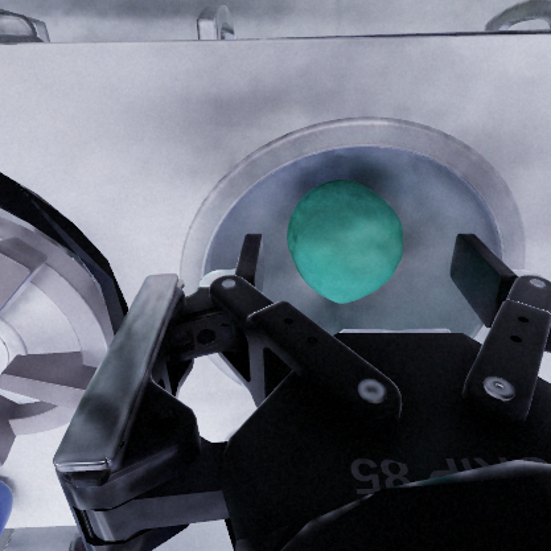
* **the green ball at (327,243) to the surface at (234,85) dist (millimetres):** 79
* **the green ball at (327,243) depth from viewpoint (millimetres):** 173
* **the surface at (461,279) range from camera (millimetres):** 152
* **the surface at (327,401) distance to camera (millimetres):** 81
* **camera depth of the surface at (218,136) (millimetres):** 143
* **nearer of the surface at (234,85) and the surface at (193,518):** surface at (193,518)
* **the surface at (461,279) distance from the surface at (432,116) (millimetres):** 67
